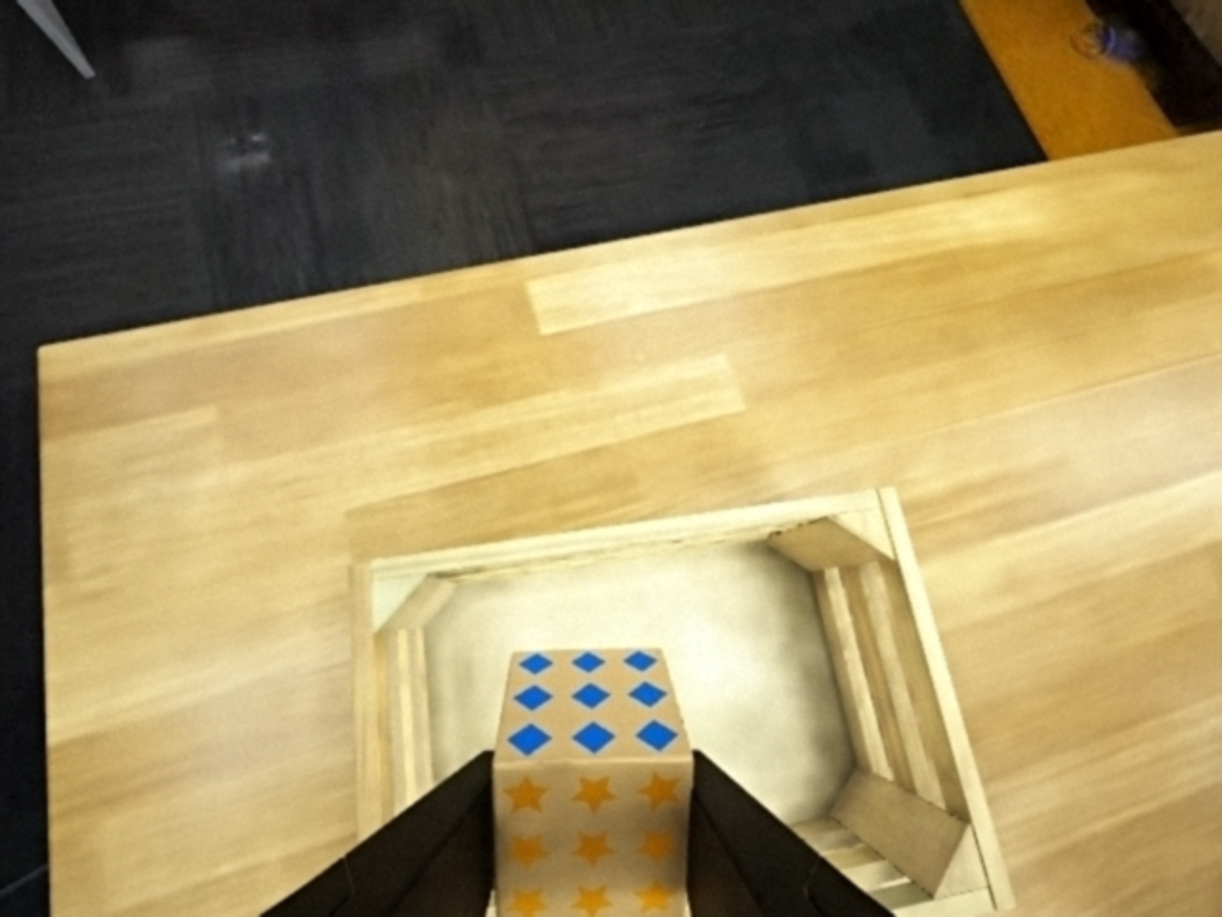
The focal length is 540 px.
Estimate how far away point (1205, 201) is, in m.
0.289
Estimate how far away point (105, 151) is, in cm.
104.7
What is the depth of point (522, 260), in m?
0.243
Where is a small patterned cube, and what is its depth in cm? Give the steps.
Location: (589, 805)
Edge pixels: (493, 782), (693, 782)
Apparent size = 693 - 493 = 200 px
Real size ≈ 2.9 cm
Depth = focal length × real size / apparent size = 540 × 2.9 / 200 = 7.8 cm
